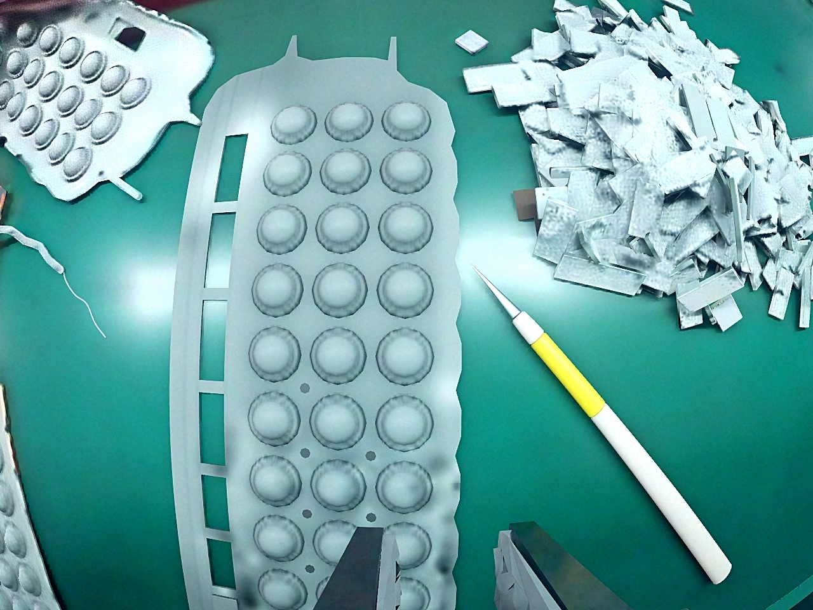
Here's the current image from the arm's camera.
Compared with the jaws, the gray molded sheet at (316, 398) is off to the left.
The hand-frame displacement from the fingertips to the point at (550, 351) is 4 centimetres to the right, 4 centimetres up and 7 centimetres forward.
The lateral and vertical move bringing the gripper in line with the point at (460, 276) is 1 centimetre to the right and 7 centimetres up.
